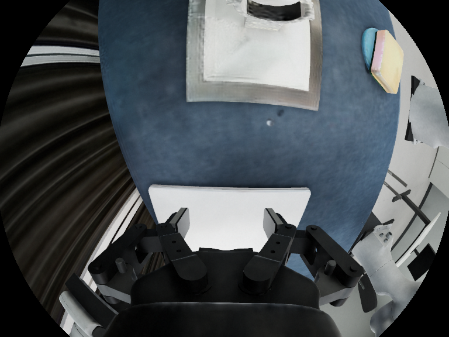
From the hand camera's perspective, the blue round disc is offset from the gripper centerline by 23.2 centimetres up.
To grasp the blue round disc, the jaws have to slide right.
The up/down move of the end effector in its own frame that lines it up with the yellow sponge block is 19.7 centimetres up.
